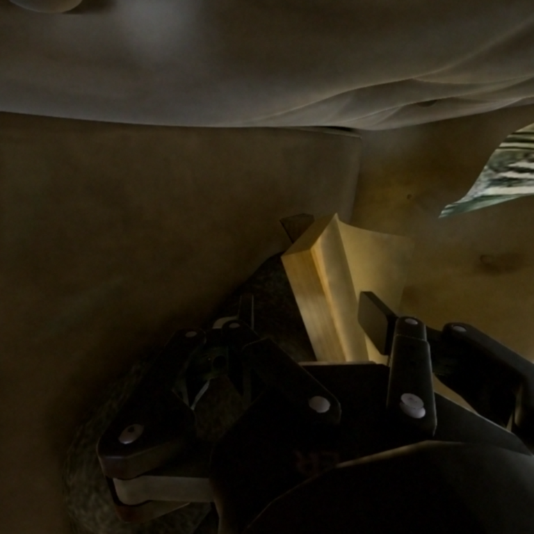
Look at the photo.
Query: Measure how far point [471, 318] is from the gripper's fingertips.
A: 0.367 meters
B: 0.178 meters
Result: A
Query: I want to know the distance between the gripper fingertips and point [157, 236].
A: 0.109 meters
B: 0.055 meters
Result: A
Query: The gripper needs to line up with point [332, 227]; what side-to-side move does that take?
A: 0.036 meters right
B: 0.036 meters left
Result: A
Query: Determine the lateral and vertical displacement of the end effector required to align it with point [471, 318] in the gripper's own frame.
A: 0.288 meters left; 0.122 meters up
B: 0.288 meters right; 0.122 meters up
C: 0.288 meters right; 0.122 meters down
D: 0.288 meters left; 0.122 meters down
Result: C
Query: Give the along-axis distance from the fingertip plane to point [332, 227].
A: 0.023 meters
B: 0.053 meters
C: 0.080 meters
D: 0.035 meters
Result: C
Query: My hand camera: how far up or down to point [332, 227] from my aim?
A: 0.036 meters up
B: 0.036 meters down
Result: A
